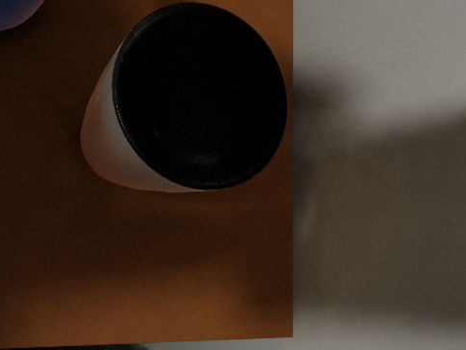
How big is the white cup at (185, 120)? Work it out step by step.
Real span ≈ 9.4 cm
Endpoints: (167, 192), (214, 5)
Apparent span = √((214 − 167)² + (192 − 5)²) = 193 px
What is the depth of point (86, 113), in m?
0.36
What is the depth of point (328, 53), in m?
0.48
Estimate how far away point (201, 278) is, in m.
0.44
